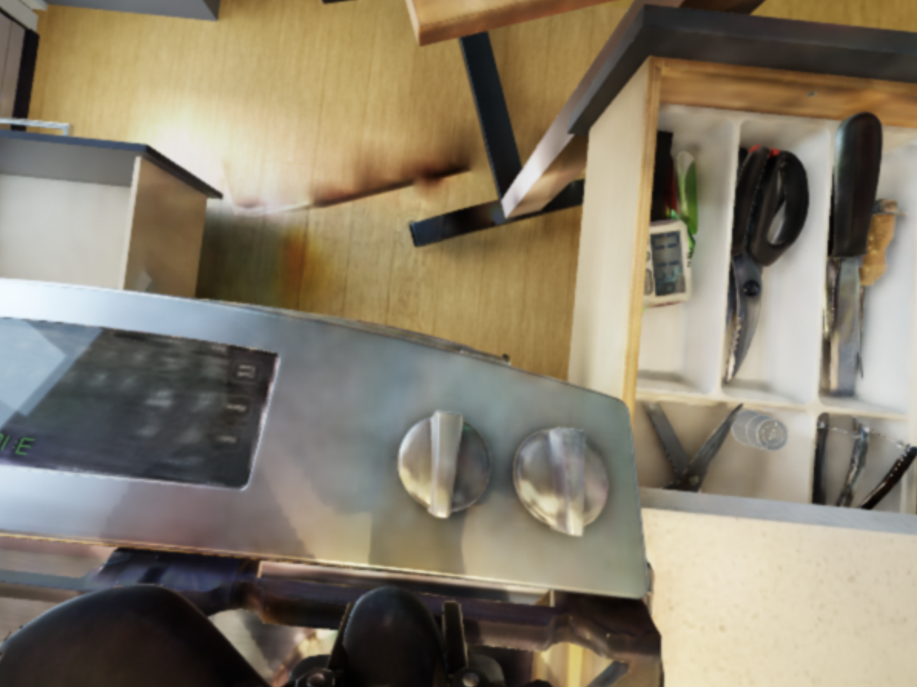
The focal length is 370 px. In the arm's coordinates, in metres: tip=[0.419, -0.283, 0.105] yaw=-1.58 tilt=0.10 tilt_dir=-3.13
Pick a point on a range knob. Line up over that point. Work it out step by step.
Range knob: at (426, 467)
Where the gripper would land: (409, 558)
Offset right in the picture ~ 0.010 m
Offset up in the picture ~ 0.048 m
Picture right, in the arm's axes = (cos(yaw), sin(yaw)) = (cos(-1.58), sin(-1.58)) = (-0.009, -1.000)
Picture up, in the arm's axes = (-sin(yaw), cos(yaw)) = (1.000, -0.009)
Move = offset right * picture right + offset up * picture up = 0.010 * (-0.009, -1.000) + 0.048 * (1.000, -0.009) = (0.048, -0.010) m
Goal = tip + move = (0.419, -0.283) + (0.048, -0.010) = (0.467, -0.293) m
Distance to move = sqrt(0.048**2 + (-0.010)**2) = 0.049 m
Lined up before the move (within 0.02 m)? 0.049 >= 0.02, so no
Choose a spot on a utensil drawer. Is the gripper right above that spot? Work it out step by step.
Utensil drawer: at (685, 40)
Where the gripper would land: (409, 558)
Offset right in the picture ~ 0.219 m
Offset up in the picture ~ 0.358 m
Picture right, in the arm's axes = (cos(yaw), sin(yaw)) = (cos(-1.58), sin(-1.58)) = (-0.009, -1.000)
Picture up, in the arm's axes = (-sin(yaw), cos(yaw)) = (1.000, -0.009)
Move = offset right * picture right + offset up * picture up = 0.219 * (-0.009, -1.000) + 0.358 * (1.000, -0.009) = (0.356, -0.222) m
Goal = tip + move = (0.419, -0.283) + (0.356, -0.222) = (0.775, -0.505) m
Distance to move = sqrt(0.356**2 + (-0.222)**2) = 0.420 m
Lined up (within 0.02 m)? 0.420 >= 0.02, so no
